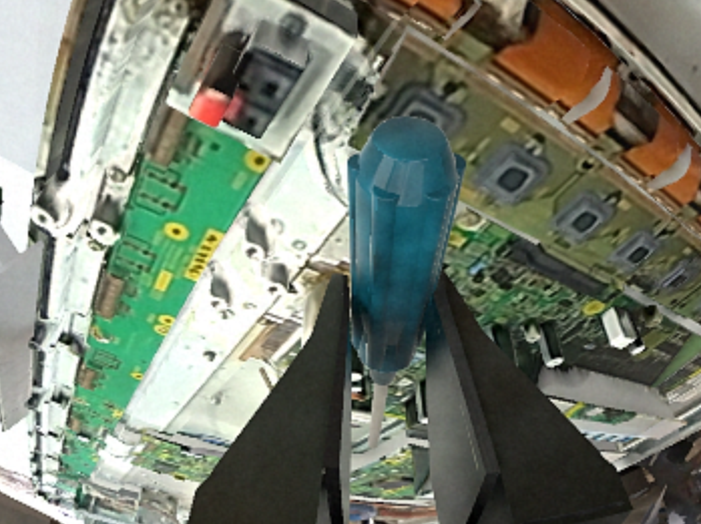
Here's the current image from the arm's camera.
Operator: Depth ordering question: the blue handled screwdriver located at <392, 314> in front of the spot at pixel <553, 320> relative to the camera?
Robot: yes
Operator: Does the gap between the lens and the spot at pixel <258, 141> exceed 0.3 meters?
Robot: no
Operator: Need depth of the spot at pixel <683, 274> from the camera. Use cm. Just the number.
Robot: 19.8
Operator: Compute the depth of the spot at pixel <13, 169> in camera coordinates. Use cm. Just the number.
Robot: 15.8
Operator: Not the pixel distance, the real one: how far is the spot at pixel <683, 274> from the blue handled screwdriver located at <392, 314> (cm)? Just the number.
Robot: 17.1
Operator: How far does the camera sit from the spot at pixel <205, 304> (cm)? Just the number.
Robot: 23.5
